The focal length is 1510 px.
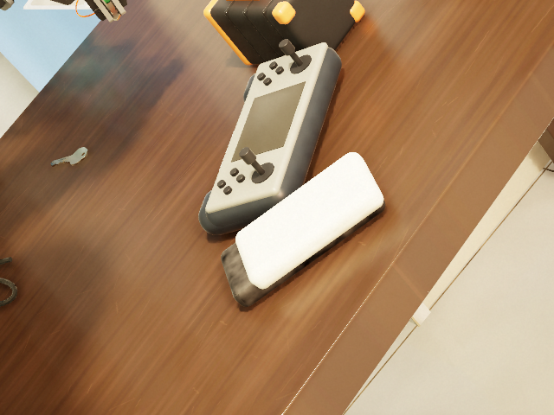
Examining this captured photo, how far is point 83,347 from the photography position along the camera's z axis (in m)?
1.382

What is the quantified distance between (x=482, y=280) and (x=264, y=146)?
0.996 m

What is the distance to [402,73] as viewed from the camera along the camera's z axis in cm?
137.3

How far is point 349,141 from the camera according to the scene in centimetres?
135.0

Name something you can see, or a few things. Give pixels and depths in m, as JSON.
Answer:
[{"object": "silver key", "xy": [77, 159], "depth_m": 1.630}]

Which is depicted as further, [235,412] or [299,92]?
[299,92]

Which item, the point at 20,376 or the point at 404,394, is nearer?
the point at 20,376

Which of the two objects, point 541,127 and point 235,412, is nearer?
point 235,412

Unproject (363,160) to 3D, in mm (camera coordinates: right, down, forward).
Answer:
(74, -40, 1288)

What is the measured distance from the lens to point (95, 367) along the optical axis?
1348mm

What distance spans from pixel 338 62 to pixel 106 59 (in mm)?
433

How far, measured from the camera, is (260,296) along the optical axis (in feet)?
4.142

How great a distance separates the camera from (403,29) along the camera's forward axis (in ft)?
4.664

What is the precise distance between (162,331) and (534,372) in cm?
90.0

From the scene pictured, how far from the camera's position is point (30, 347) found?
143.5 centimetres

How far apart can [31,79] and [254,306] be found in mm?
1749

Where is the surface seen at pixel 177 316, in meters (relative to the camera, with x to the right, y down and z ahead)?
(-0.088, 0.096, 1.326)

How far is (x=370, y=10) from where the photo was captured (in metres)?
1.481
